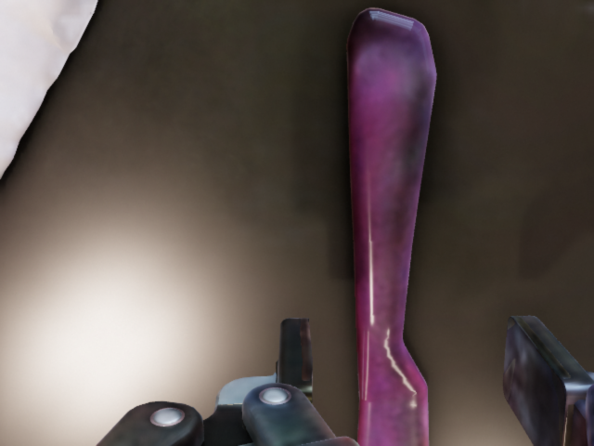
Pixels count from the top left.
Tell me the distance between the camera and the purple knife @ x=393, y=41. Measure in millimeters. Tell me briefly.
That's 176 millimeters.
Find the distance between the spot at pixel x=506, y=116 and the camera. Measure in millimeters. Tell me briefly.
Estimated at 188 millimeters.
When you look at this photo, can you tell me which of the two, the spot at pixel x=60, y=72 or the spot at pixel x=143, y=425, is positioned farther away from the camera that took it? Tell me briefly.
The spot at pixel x=60, y=72 sits farther back.
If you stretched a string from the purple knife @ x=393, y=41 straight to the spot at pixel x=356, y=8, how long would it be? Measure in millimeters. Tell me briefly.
Somewhere around 14 millimeters.
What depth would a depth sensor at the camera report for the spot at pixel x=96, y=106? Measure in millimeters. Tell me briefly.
The spot at pixel x=96, y=106 sits about 187 millimeters away.
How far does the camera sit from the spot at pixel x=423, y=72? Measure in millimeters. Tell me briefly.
About 178 millimeters.
